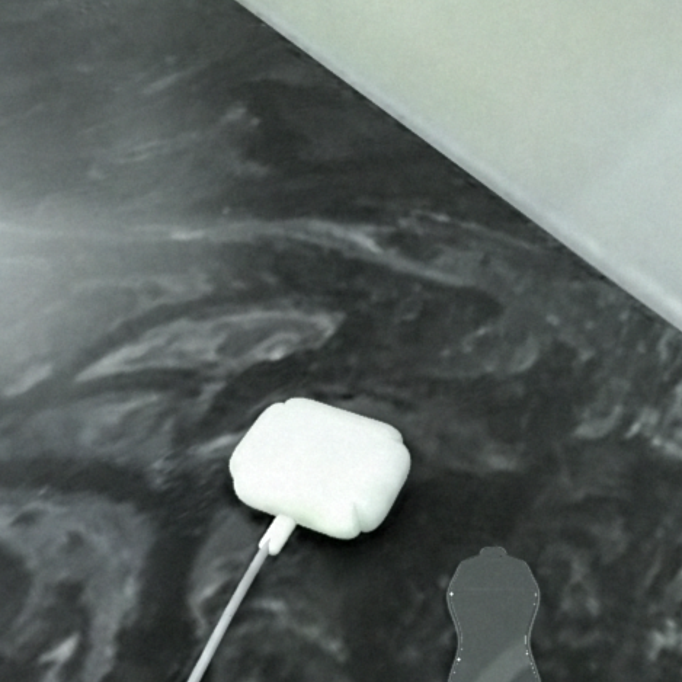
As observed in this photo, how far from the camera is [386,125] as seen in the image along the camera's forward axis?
0.48 m

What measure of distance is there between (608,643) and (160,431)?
182mm

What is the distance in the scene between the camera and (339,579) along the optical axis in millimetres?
289

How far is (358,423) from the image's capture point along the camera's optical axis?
30.5 cm

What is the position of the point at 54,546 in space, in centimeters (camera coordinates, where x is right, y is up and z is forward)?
(-9.4, -6.8, 31.5)

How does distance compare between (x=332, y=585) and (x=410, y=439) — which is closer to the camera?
(x=332, y=585)

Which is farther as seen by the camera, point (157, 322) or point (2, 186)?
point (2, 186)

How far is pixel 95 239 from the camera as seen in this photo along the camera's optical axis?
0.43m

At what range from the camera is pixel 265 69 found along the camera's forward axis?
53.6 centimetres

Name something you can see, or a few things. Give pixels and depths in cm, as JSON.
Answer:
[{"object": "flat grey utensil", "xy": [498, 620], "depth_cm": 25.7}, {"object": "white rounded block", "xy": [339, 467], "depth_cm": 29.3}]

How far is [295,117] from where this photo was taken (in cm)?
49.2

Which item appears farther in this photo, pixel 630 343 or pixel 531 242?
pixel 531 242

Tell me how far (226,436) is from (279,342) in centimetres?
5.0

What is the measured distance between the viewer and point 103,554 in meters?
0.31

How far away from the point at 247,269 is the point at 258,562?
15.8 cm

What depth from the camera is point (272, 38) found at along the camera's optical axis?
22.24 inches

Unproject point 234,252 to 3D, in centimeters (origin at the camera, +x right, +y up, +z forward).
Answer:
(-4.8, 4.3, 41.3)

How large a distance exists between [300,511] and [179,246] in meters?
0.18
